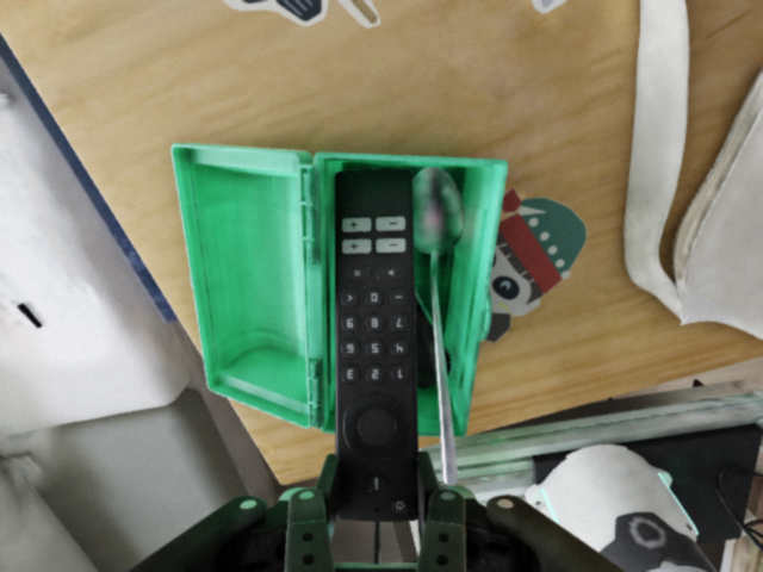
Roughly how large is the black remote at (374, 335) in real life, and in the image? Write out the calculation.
True size ≈ 15.7 cm
Edge pixels: (373, 168), (377, 521)
Apparent size = √((377 - 373)² + (521 - 168)²) = 353 px
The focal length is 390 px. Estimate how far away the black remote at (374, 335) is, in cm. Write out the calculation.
Depth = focal length × true size / apparent size = 390 × 15.7 / 353 = 17.3 cm
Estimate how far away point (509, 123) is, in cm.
20.2
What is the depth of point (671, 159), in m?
0.191
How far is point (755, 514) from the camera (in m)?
0.558
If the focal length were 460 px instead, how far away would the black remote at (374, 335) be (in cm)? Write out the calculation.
Depth = focal length × true size / apparent size = 460 × 15.7 / 353 = 20.5 cm
